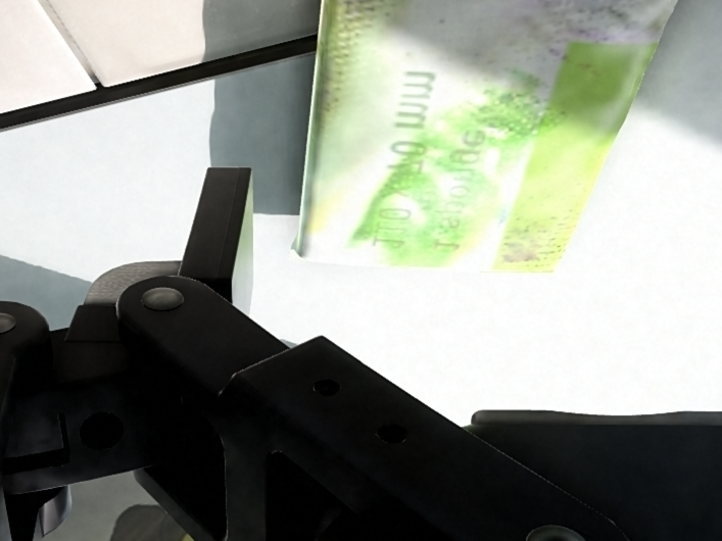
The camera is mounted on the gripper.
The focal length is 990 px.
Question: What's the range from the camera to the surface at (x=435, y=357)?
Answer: 13.3 in.

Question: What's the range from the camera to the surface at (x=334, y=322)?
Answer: 12.5 in.

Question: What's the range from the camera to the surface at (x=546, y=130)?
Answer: 8.8 in.

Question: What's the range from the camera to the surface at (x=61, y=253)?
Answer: 11.1 in.

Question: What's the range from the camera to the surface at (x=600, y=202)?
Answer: 10.8 in.

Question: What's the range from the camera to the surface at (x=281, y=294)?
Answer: 12.0 in.

